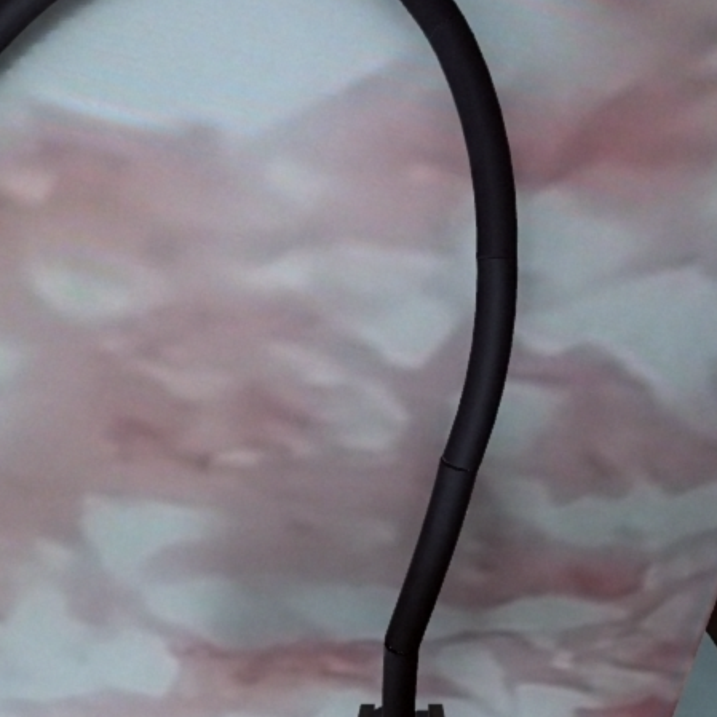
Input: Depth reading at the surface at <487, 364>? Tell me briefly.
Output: Roughly 13.2 cm.
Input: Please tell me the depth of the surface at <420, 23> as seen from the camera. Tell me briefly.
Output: Approximately 13.7 cm.
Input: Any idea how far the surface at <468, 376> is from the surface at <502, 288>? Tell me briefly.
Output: Around 1.7 cm, point to point.
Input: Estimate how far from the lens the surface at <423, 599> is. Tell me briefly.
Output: Close to 14.3 cm.
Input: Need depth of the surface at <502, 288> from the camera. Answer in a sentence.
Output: That's 13.0 cm.
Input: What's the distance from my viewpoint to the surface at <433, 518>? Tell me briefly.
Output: 13.9 cm, roughly.
